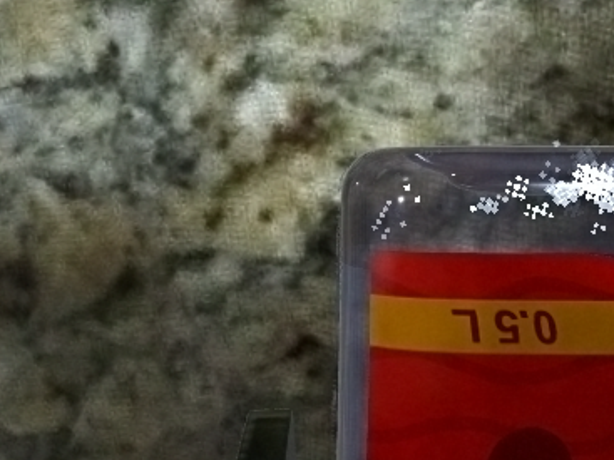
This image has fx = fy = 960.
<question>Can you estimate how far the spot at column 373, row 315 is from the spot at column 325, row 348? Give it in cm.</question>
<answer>6.0 cm.</answer>
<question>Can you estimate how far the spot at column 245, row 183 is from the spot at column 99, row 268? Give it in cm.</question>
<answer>3.5 cm.</answer>
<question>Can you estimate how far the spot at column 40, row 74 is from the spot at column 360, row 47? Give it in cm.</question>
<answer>6.5 cm.</answer>
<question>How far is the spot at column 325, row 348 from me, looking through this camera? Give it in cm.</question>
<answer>20.0 cm.</answer>
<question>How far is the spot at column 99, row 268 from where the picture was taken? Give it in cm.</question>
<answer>20.2 cm.</answer>
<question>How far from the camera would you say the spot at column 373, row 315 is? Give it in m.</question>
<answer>0.141 m.</answer>
